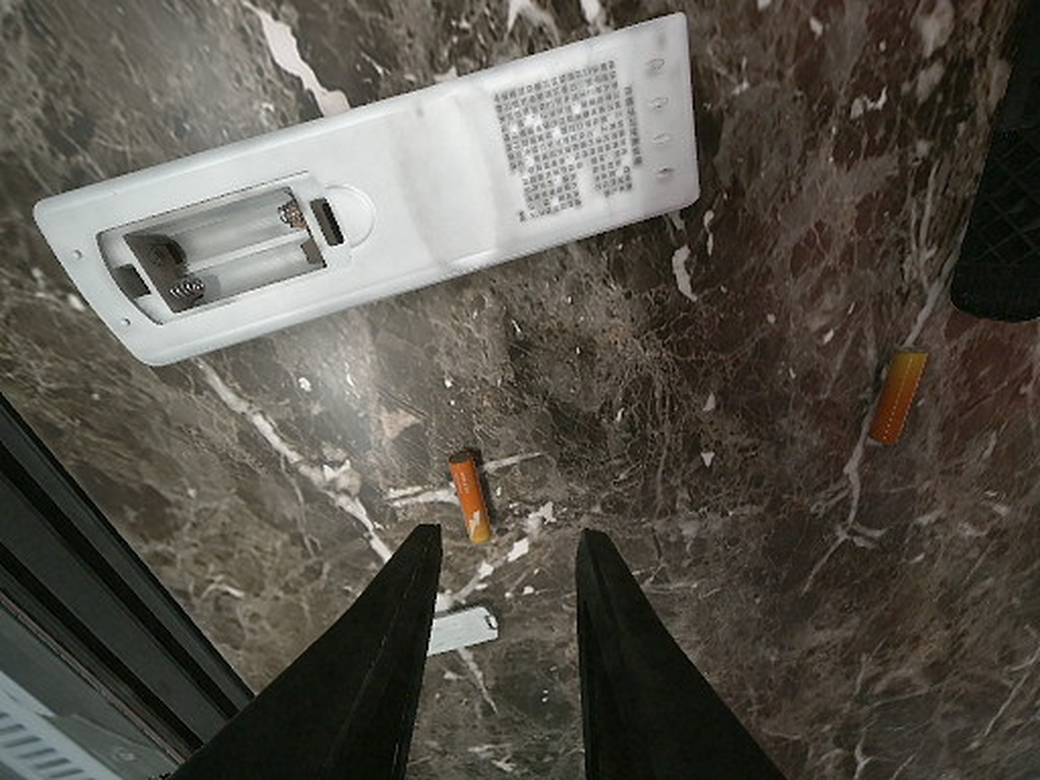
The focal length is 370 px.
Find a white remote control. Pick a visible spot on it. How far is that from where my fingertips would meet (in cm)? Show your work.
Where the fingertips would meet: pixel (504, 547), depth ~ 9.9 cm
White remote control: pixel (354, 198), depth ~ 10.2 cm
Ahead = object depth - fingertip depth = 10.2 - 9.9 = 0.3 cm
Right of the fingertips ~ -4.1 cm
Down from the fingertips ~ -9.4 cm
Straight-line distance = sqrt(ahead**2 + right**2 + down**2) = sqrt(0.3**2 + (-4.1)**2 + (-9.4)**2) = 10.3 cm
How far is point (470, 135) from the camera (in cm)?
9.9
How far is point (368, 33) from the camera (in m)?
0.104
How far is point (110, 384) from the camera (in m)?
0.132
